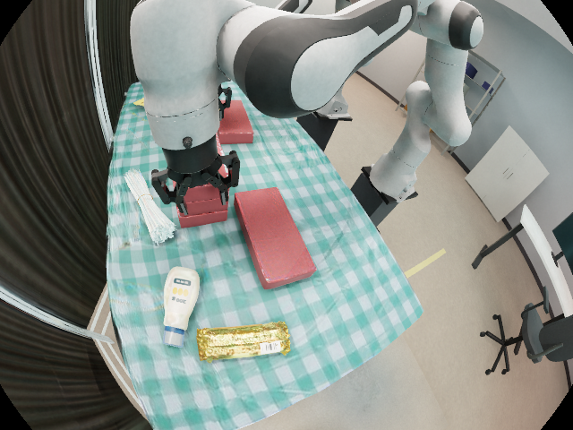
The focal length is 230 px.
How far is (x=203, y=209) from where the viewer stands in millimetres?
470

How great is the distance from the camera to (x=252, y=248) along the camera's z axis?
475 mm

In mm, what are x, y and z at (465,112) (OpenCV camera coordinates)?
(477, -274, 438)

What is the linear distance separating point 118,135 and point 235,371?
79.1 centimetres

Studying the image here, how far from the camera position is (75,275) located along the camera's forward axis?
21.68 inches

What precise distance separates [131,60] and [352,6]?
135.3 cm

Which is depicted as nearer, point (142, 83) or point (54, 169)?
point (142, 83)

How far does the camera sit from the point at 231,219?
1.777 ft

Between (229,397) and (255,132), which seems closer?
(229,397)

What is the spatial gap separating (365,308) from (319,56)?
51.6 cm

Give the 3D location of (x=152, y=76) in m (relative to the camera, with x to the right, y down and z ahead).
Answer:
(-0.121, -0.125, 0.156)

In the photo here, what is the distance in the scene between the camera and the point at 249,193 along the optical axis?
0.55 m

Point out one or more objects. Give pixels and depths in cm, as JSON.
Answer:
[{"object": "red brick", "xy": [282, 248], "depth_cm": 48.2}, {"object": "cream mayonnaise bottle", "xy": [181, 292], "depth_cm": 37.5}, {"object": "golden snack pack", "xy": [244, 338], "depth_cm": 35.5}]

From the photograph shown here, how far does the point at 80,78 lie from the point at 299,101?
658 mm

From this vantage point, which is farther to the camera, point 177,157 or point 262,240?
point 262,240

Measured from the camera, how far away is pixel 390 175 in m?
0.70

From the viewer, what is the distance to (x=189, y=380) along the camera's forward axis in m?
0.32

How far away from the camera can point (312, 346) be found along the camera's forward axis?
0.42 metres
